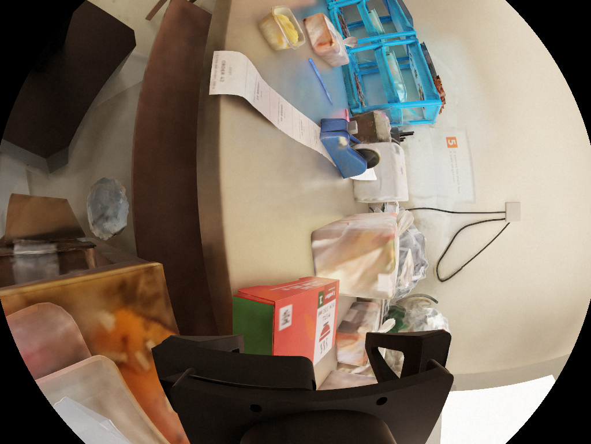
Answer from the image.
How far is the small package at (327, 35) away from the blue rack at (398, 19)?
~49.9 cm
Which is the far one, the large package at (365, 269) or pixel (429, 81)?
pixel (429, 81)
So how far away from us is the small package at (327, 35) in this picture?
~35.1 cm
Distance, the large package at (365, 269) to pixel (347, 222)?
~10.4 cm
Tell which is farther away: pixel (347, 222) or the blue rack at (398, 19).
the blue rack at (398, 19)
